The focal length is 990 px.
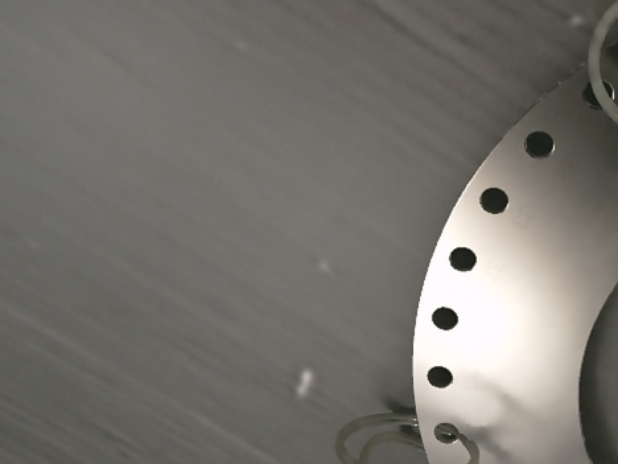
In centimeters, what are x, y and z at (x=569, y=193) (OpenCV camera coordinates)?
(3.9, -0.6, 14.3)

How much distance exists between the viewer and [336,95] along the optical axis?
0.15 m

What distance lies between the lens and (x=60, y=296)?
0.18 metres

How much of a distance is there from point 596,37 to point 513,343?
5.3cm

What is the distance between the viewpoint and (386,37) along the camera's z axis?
0.473 ft

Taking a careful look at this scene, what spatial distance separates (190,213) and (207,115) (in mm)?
18

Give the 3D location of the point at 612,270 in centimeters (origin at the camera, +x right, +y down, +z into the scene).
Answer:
(4.6, 0.6, 14.7)

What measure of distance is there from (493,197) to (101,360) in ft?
0.26

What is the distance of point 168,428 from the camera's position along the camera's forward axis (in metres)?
0.19

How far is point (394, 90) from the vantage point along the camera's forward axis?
0.15 m

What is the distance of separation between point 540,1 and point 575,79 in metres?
0.01

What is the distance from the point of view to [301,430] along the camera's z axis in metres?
0.18

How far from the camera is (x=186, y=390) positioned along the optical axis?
0.18 meters

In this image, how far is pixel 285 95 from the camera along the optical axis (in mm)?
152

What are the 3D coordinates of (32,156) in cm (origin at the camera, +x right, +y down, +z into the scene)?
(-4.4, -1.2, 16.8)

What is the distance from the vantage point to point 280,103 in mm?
153
